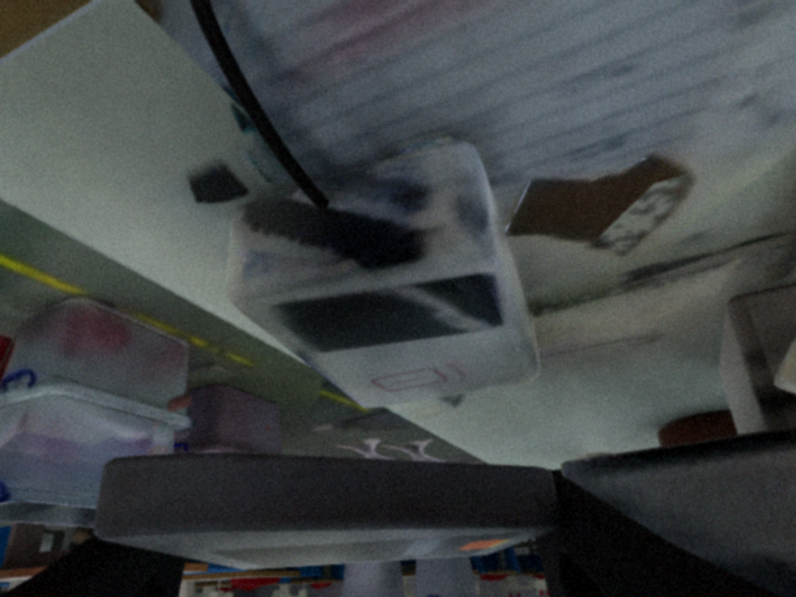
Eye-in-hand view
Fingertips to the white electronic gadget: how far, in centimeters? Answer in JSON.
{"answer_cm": 5.5}

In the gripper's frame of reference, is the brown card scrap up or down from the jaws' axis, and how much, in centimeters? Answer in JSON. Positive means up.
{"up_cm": 3.7}

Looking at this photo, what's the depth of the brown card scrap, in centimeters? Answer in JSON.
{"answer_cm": 16.9}

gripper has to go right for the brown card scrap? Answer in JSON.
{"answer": true}

